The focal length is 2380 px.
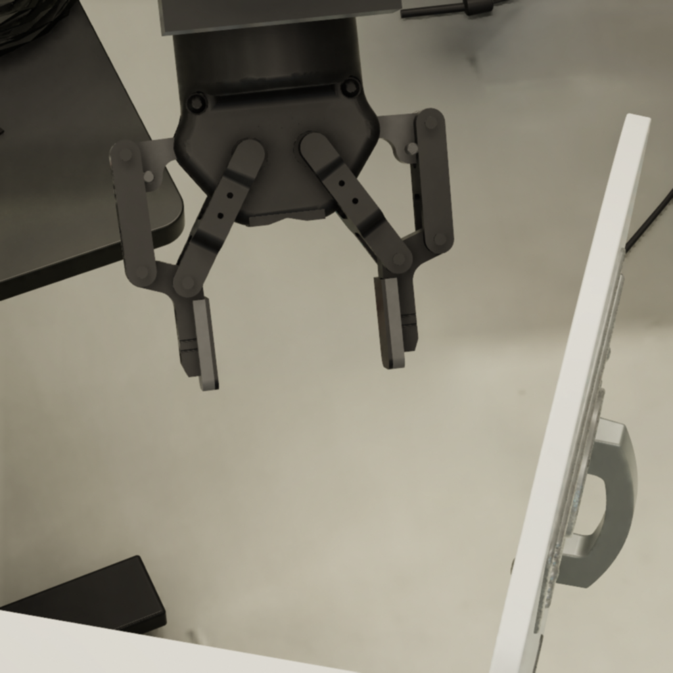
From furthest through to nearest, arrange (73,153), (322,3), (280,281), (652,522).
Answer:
(280,281) → (652,522) → (73,153) → (322,3)

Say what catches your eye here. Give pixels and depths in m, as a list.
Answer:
- door (574, 447): 0.811 m

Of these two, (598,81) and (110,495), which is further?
(598,81)

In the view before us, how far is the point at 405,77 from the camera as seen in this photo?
2.601 meters

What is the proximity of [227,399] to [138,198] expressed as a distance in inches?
55.07

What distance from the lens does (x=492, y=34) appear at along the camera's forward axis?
8.664ft

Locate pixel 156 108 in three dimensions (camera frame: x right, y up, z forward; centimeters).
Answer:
(-19.4, 24.6, 257.0)

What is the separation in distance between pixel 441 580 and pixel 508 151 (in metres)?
0.534

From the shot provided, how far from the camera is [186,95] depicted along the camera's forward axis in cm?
95.5

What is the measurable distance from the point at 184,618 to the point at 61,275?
0.763 m

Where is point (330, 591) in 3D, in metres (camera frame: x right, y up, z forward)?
(-0.006, -0.238, 2.223)

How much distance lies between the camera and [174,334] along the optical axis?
239.4cm

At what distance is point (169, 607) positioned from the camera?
221.1 cm

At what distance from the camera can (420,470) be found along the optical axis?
2303mm

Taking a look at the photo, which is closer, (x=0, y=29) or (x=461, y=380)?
(x=0, y=29)

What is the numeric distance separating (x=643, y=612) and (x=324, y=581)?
0.980 ft

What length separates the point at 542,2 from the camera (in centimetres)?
267.1

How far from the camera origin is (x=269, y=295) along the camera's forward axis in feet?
7.954
